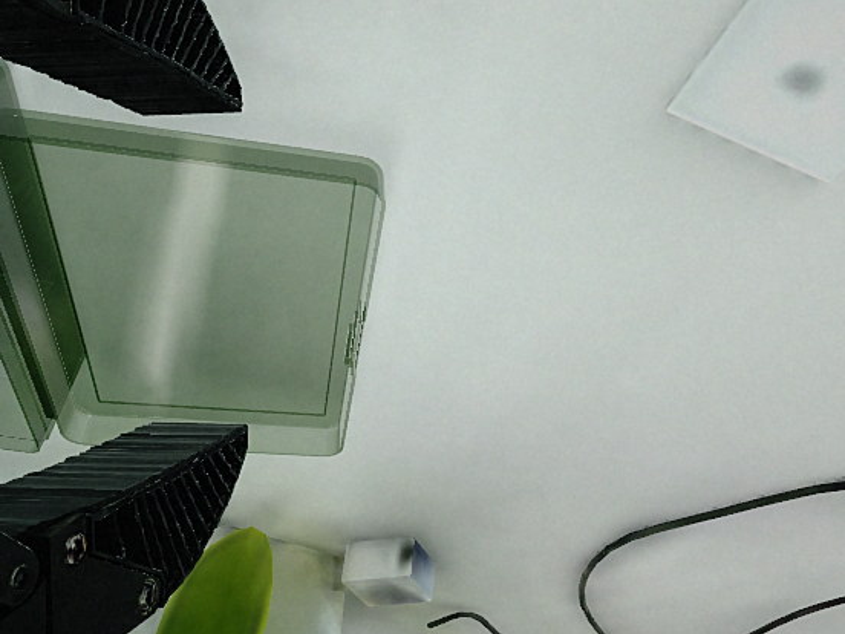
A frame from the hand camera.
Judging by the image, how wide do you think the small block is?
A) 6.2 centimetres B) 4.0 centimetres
A
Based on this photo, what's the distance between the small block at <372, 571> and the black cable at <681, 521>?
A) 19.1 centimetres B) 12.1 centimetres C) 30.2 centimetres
A
